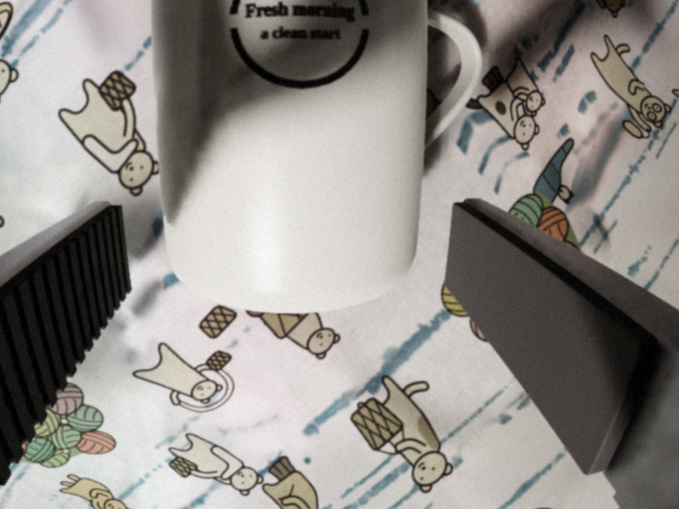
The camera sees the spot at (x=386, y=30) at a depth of 9.3 centimetres.
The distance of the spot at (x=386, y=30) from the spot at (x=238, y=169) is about 4.5 centimetres.
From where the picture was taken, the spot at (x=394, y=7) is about 9.3 centimetres away.
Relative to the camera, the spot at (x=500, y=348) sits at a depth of 7.7 centimetres.
